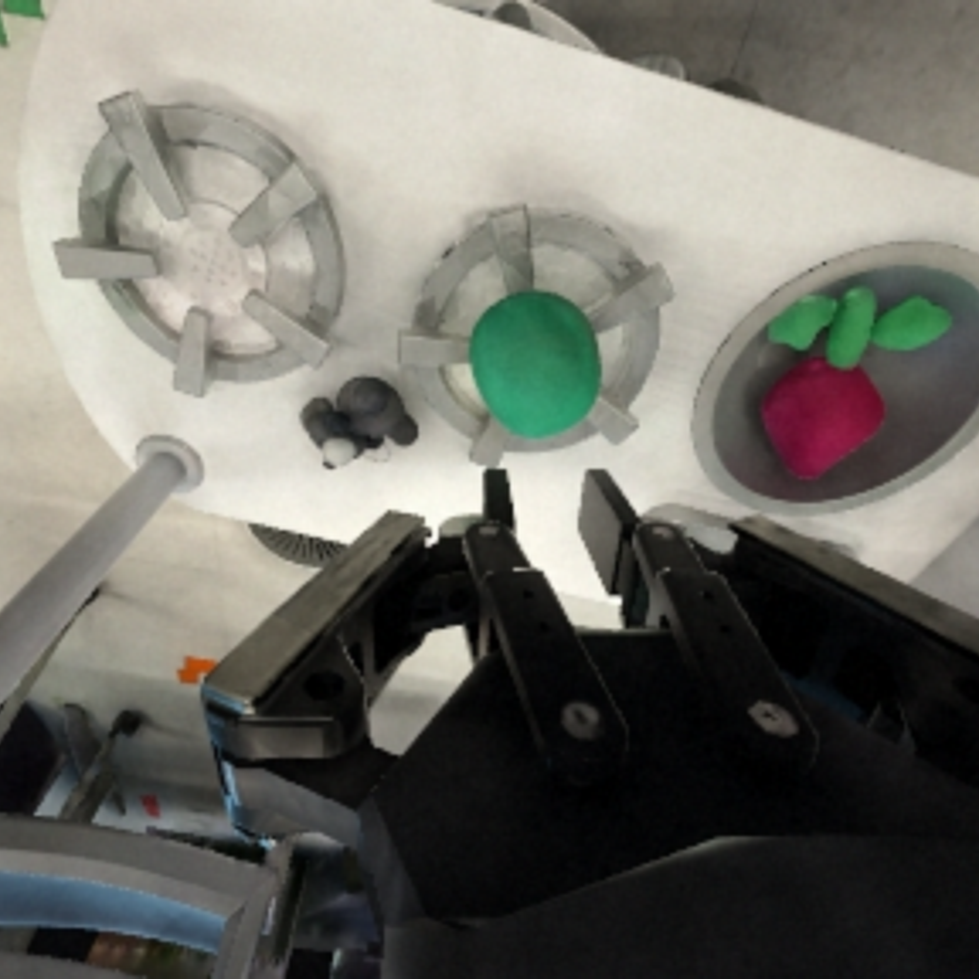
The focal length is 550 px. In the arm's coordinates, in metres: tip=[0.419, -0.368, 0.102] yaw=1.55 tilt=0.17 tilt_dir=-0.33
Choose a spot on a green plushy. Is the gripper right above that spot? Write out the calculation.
Green plushy: pixel (528, 375)
Going straight down, the gripper lands at: (526, 386)
Gap right in the picture ≈ 0.000 m
Gap up in the picture ≈ 0.005 m
Picture right, in the arm's axes = (cos(yaw), sin(yaw)) = (cos(1.55), sin(1.55)) = (0.021, 1.000)
Picture up, in the arm's axes = (-sin(yaw), cos(yaw)) = (-1.000, 0.021)
Move = gap right × picture right + gap up × picture up = 0.000 × (0.021, 1.000) + 0.005 × (-1.000, 0.021) = (-0.005, 0.000) m
New position = tip + move = (0.419, -0.368) + (-0.005, 0.000) = (0.414, -0.368) m
Length of the move = √((-0.005)² + 0.000²) = 0.005 m
Lined up (within 0.02 m)? 0.005 < 0.02, so yes
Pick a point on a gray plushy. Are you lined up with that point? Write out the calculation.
Gray plushy: pixel (355, 409)
Going straight down, the gripper lands at: (526, 386)
Gap right in the picture ≈ -0.087 m
Gap up in the picture ≈ -0.038 m
Picture right, in the arm's axes = (cos(yaw), sin(yaw)) = (cos(1.55), sin(1.55)) = (0.021, 1.000)
Picture up, in the arm's axes = (-sin(yaw), cos(yaw)) = (-1.000, 0.021)
Move = gap right × picture right + gap up × picture up = -0.087 × (0.021, 1.000) + (-0.038) × (-1.000, 0.021) = (0.036, -0.088) m
New position = tip + move = (0.419, -0.368) + (0.036, -0.088) = (0.455, -0.456) m
Length of the move = √(0.036² + (-0.088)²) = 0.095 m
Lined up (within 0.02 m)? 0.095 ≥ 0.02, so no
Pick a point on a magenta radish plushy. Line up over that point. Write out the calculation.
Magenta radish plushy: pixel (810, 443)
Going straight down, the gripper lands at: (526, 386)
Gap right in the picture ≈ 0.181 m
Gap up in the picture ≈ -0.063 m
Picture right, in the arm's axes = (cos(yaw), sin(yaw)) = (cos(1.55), sin(1.55)) = (0.021, 1.000)
Picture up, in the arm's axes = (-sin(yaw), cos(yaw)) = (-1.000, 0.021)
Move = gap right × picture right + gap up × picture up = 0.181 × (0.021, 1.000) + (-0.063) × (-1.000, 0.021) = (0.067, 0.180) m
New position = tip + move = (0.419, -0.368) + (0.067, 0.180) = (0.486, -0.188) m
Length of the move = √(0.067² + 0.180²) = 0.192 m
Lined up already (within 0.02 m)? 0.192 ≥ 0.02, so no
